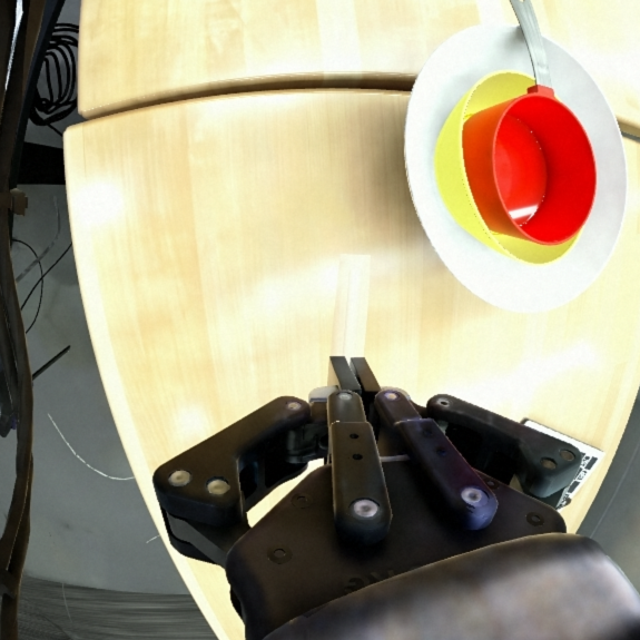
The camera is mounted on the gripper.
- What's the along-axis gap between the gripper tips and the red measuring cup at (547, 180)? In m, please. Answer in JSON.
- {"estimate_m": 0.061}
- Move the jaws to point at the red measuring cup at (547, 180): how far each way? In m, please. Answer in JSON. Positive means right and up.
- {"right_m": 0.155, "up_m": 0.109}
